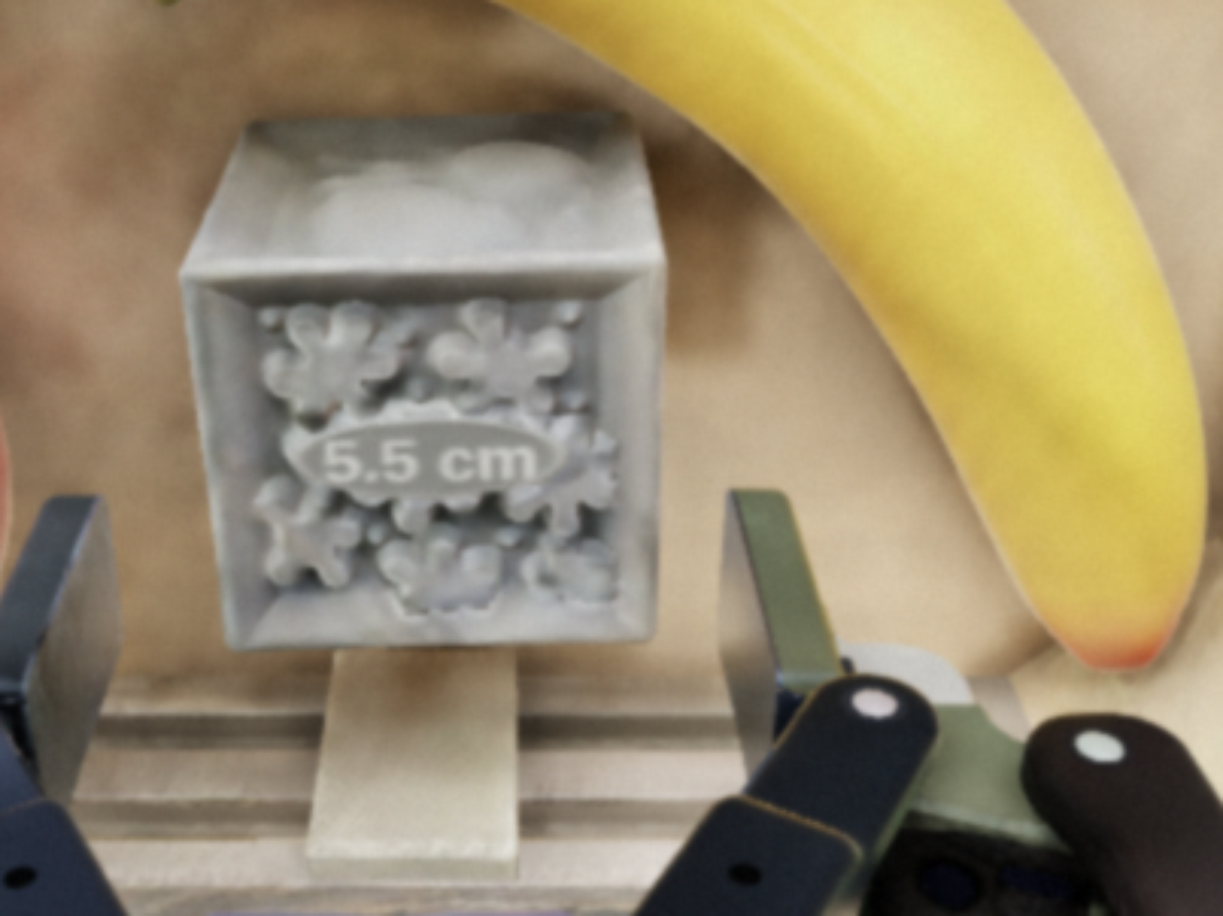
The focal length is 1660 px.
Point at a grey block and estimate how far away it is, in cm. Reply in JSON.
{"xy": [471, 447], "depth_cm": 19.8}
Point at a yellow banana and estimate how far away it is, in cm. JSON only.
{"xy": [1033, 377], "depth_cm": 21.3}
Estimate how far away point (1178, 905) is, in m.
0.13
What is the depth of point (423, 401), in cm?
19.7
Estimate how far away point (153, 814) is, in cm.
25.4
